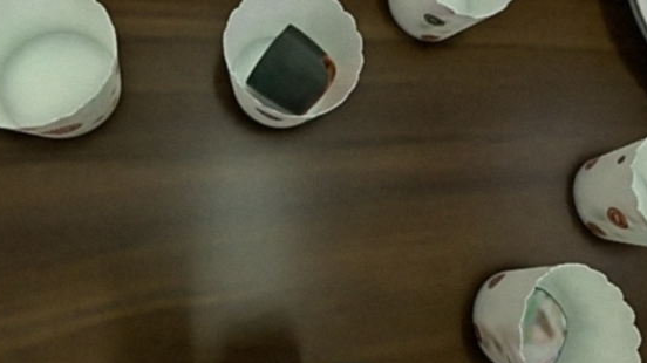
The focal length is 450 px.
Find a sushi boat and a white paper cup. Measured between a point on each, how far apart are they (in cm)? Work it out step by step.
Sushi boat: at (301, 67), depth: about 18.1 cm
White paper cup: at (611, 358), depth: about 20.6 cm
Difference in the image plane: about 19.1 cm
Depth difference = 20.6 - 18.1 = 2.5 cm
Total distance = sqrt(difference in the image plane^2 + depth difference^2) = sqrt(19.1^2 + 2.5^2) = 19.3 cm
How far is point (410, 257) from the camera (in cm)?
22.9
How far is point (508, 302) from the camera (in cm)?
20.2
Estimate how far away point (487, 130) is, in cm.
25.8
